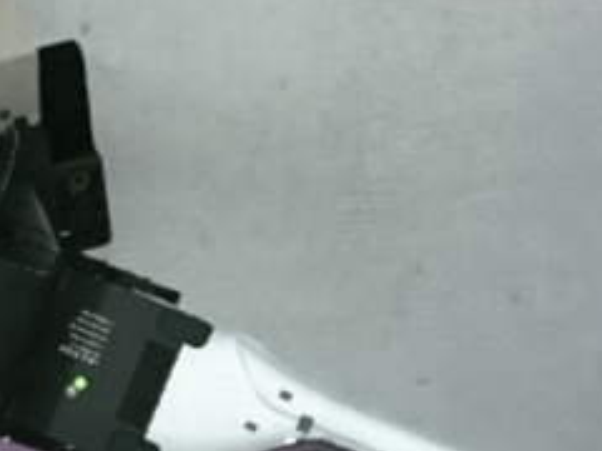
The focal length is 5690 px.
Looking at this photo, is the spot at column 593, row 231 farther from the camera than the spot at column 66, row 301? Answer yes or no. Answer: Yes
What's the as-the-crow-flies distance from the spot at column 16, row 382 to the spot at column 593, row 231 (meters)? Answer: The distance of the spot at column 16, row 382 from the spot at column 593, row 231 is about 0.41m.
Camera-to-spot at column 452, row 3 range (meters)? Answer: The camera sees the spot at column 452, row 3 at a depth of 2.58m.
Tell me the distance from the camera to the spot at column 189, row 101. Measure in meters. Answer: The depth of the spot at column 189, row 101 is 2.56m.
